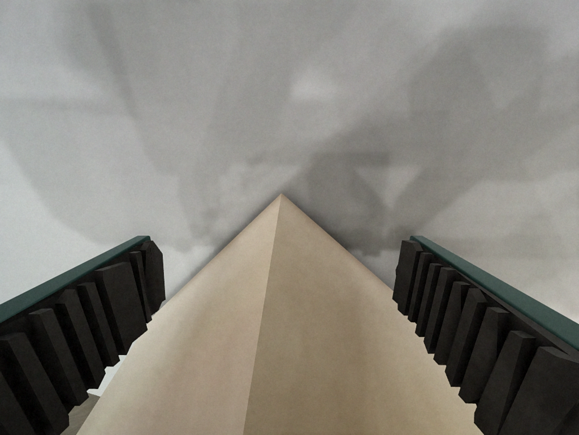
(1) How far is the surface at [370, 423] located from the surface at [401, 335]? Use a full sentence.
Solution: The estimated distance from the surface at [401, 335] to the surface at [370, 423] is 1.9 inches.
(2) Which is farther from the spot the photo was taken from, the surface at [100, 403] or the surface at [264, 375]? Use a full sentence.
Solution: Of the surface at [100, 403] and the surface at [264, 375], the one farther from the camera is the surface at [100, 403].
(3) Need the closer of the surface at [370, 423] and the surface at [350, 269] to the camera. Use a full sentence.
Solution: Of the surface at [370, 423] and the surface at [350, 269], nearest the camera position is the surface at [370, 423].
(4) The surface at [401, 335]: less than 6.8 inches from camera? Write 1 for yes and 0 for no.
Solution: 1
